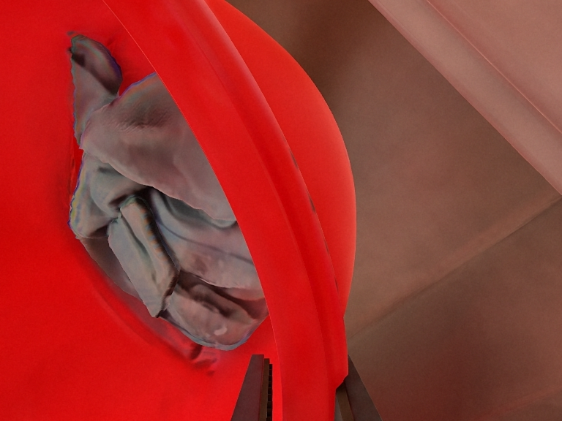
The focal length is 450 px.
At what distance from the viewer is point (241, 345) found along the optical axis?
0.361 meters

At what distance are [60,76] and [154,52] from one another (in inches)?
10.28

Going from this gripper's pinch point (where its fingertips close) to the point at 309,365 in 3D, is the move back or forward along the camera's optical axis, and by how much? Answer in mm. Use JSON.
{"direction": "back", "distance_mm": 23}

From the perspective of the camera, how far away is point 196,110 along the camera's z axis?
122mm

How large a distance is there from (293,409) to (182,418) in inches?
8.23

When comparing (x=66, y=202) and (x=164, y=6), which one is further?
(x=66, y=202)

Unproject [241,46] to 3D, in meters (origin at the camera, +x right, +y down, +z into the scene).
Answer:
(-0.015, -0.063, 0.173)

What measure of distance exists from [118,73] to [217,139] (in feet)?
0.760

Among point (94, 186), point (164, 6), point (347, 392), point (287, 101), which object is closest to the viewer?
point (164, 6)

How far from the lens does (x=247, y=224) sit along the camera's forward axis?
0.421 feet

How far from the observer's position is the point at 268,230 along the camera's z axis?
4.97 inches

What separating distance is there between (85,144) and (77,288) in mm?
145

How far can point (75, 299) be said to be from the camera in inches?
15.23

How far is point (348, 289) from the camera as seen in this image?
0.737 ft

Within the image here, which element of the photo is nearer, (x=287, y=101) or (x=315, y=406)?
(x=315, y=406)

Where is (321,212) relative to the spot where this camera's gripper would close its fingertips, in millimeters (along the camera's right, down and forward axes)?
(9, -62, 17)

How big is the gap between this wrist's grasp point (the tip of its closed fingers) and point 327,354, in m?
0.034

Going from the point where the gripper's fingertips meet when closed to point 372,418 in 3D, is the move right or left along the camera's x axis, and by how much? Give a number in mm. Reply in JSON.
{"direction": "right", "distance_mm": 18}

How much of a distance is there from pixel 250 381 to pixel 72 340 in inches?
11.15

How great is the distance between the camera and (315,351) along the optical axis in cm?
13.5

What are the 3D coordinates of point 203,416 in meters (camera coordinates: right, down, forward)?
(-0.055, 0.146, 0.320)

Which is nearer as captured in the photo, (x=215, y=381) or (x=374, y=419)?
(x=374, y=419)

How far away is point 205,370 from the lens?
0.356m

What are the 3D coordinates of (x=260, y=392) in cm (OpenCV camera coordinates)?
(-0.6, 5.6, 13.8)

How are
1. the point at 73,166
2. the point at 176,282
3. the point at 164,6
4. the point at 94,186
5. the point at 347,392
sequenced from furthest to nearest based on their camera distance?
the point at 73,166
the point at 176,282
the point at 94,186
the point at 347,392
the point at 164,6

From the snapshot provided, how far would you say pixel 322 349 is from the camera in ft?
0.440

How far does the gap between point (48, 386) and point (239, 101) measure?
1.066 feet
